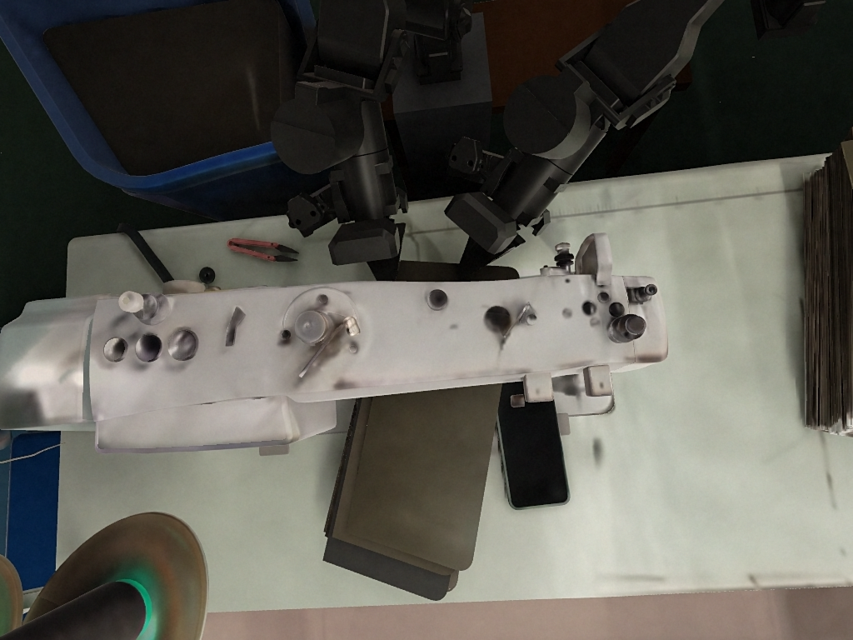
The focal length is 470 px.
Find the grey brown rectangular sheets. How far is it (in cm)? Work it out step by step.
Pixel: (396, 506)
Edges: (360, 457), (486, 478)
Size in the image = sqrt((486 - 360)^2 + (478 - 457)^2) = 128 px
Actual size ≈ 13.9 cm
Depth = focal length * actual size / size in the image = 470 * 13.9 / 128 = 51.0 cm
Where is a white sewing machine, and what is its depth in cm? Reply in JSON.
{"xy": [270, 368], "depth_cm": 40.3}
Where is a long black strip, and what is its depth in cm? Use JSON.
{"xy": [166, 276], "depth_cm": 66.4}
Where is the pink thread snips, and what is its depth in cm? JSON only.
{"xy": [265, 256], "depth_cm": 65.0}
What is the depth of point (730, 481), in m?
0.56
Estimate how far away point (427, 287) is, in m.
0.41
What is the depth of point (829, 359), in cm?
53.2
